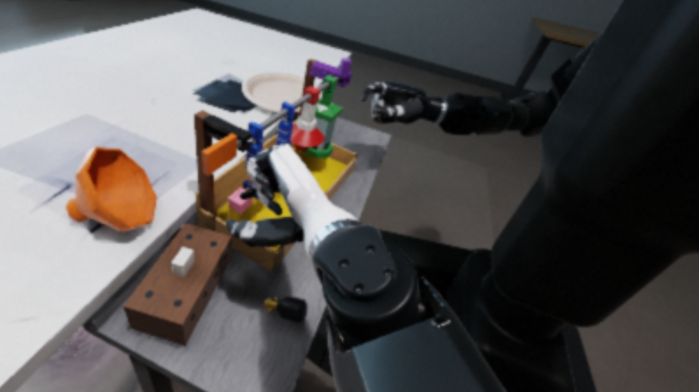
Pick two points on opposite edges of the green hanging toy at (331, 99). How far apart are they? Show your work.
Actual size ~ 7.9 cm
Edges: (326, 120), (337, 78)
Size in pixels = sqrt((337 - 326)**2 + (120 - 78)**2) = 43 px
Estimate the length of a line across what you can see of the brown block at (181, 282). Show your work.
Actual size ~ 8.2 cm
Edges: (152, 267), (210, 297)
Size in pixels = sqrt((210 - 152)**2 + (297 - 267)**2) = 65 px
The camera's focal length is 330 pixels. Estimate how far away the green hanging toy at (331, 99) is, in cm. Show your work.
Depth = focal length * actual size / size in pixels = 330 * 7.9 / 43 = 60.6 cm
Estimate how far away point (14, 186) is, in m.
0.478
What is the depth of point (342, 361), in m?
0.183
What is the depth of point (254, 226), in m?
0.358
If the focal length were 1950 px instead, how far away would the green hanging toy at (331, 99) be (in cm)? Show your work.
Depth = focal length * actual size / size in pixels = 1950 * 7.9 / 43 = 358.3 cm
